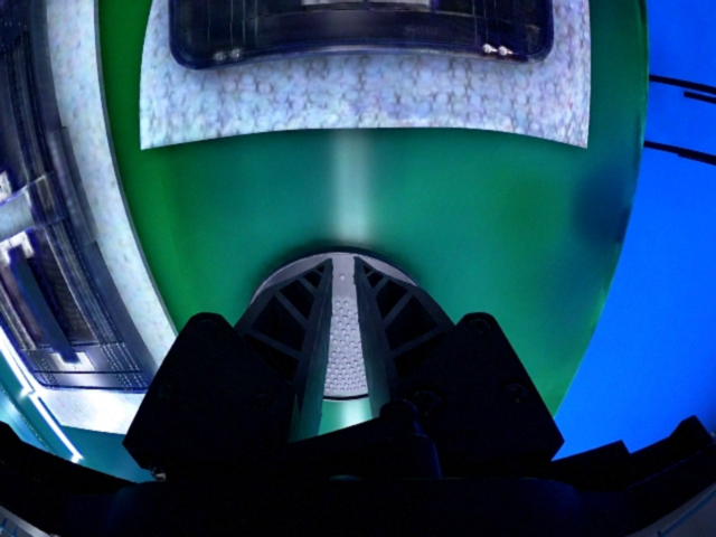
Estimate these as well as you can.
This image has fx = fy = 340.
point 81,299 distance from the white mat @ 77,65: 134 mm
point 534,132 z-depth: 133 mm
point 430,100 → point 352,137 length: 37 mm
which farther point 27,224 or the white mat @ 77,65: Point 27,224
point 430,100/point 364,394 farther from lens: Point 364,394
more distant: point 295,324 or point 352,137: Point 352,137
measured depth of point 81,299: 159 mm
